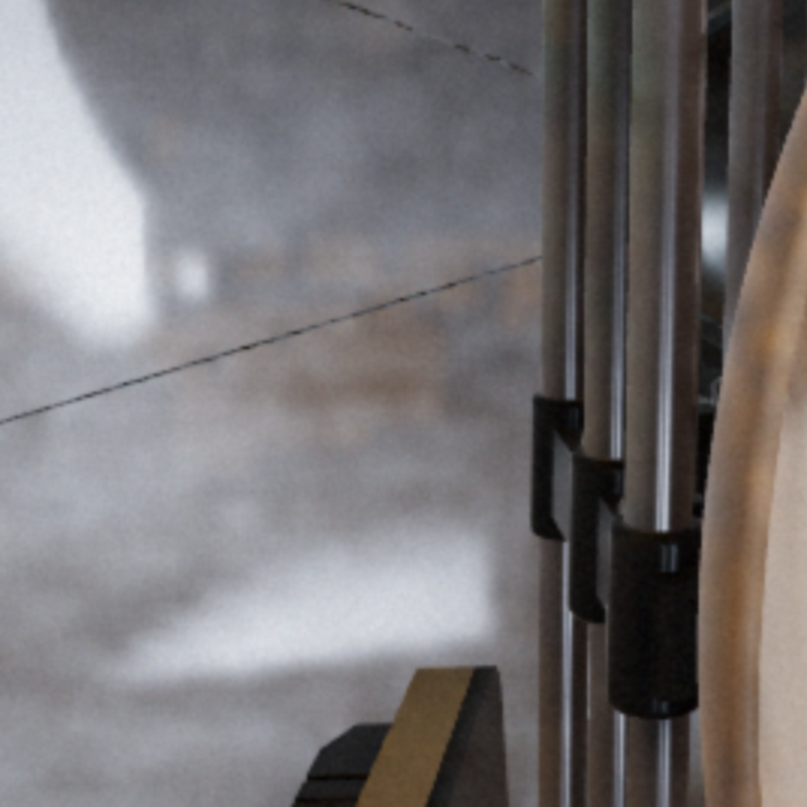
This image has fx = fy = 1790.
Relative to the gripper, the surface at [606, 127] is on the left.
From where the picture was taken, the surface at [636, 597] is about 19.0 centimetres away.
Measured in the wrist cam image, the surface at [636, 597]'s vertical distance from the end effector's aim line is 0.4 centimetres up.
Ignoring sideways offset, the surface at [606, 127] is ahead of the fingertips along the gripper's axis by 6.9 centimetres.
